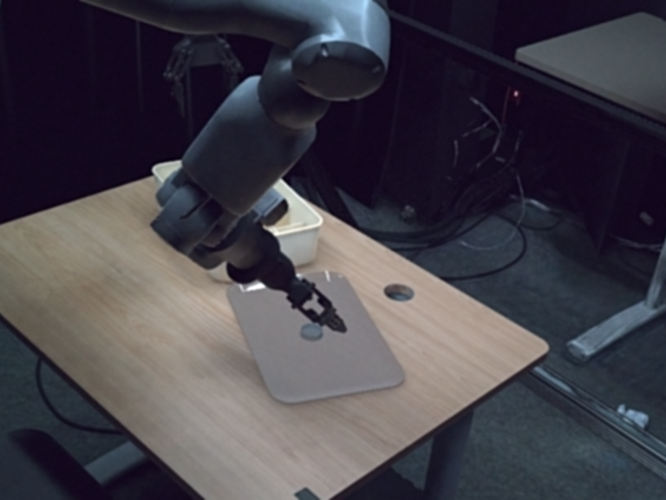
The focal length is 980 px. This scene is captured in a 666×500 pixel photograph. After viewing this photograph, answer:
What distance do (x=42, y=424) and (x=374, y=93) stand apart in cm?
136.2

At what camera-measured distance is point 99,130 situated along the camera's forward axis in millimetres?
2778

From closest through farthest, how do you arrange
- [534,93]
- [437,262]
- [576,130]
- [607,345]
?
[534,93] < [607,345] < [437,262] < [576,130]

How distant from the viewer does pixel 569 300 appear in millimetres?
2769

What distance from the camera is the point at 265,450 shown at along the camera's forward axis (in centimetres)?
125.4

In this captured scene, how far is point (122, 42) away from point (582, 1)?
53.93 inches

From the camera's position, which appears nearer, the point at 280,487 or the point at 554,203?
the point at 280,487

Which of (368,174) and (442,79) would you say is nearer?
(442,79)

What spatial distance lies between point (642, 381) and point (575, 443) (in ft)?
1.098

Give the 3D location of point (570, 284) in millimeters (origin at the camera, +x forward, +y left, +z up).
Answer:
(2842, -692, -100)

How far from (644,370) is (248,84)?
182.3cm

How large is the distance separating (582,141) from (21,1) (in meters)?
1.706

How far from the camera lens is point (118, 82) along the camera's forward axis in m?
2.750

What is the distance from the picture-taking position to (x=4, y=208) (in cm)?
266.2

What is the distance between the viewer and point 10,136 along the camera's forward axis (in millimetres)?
2585

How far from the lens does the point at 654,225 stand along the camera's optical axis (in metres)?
3.124

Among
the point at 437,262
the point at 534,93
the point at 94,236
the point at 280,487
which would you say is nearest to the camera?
the point at 280,487

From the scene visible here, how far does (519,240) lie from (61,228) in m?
1.710

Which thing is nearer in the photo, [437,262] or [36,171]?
[36,171]

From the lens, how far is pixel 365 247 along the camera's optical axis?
169.3 cm

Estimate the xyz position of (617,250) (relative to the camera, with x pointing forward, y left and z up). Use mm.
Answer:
(3032, -886, -1)

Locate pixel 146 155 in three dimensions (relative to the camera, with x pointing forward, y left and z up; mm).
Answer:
(2901, 543, 275)

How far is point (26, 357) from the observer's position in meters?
2.351
